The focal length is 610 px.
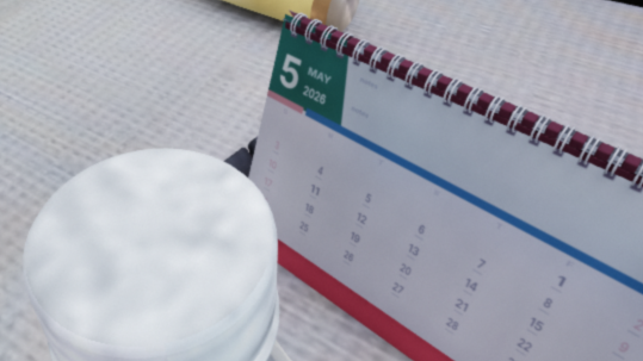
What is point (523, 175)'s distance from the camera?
0.856 feet

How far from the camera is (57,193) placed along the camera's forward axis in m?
0.079

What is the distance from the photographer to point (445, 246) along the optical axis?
291 mm

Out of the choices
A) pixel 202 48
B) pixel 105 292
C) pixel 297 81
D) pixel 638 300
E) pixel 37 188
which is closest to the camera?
pixel 105 292

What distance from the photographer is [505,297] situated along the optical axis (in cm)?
28.4

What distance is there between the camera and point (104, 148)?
0.415 meters

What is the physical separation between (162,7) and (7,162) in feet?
0.736

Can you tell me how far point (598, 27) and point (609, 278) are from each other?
366 millimetres

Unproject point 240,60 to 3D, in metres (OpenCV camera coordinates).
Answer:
(-0.067, -0.100, 0.497)

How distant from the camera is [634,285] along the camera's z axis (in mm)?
253

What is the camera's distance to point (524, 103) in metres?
0.478

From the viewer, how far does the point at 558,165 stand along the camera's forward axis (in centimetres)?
25.2

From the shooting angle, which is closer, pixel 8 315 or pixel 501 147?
pixel 501 147

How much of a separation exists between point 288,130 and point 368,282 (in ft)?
0.285

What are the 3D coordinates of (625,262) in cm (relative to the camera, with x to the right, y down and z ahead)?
(11.0, 2.9, 25.1)

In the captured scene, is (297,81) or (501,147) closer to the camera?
(501,147)

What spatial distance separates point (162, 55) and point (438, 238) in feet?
0.999
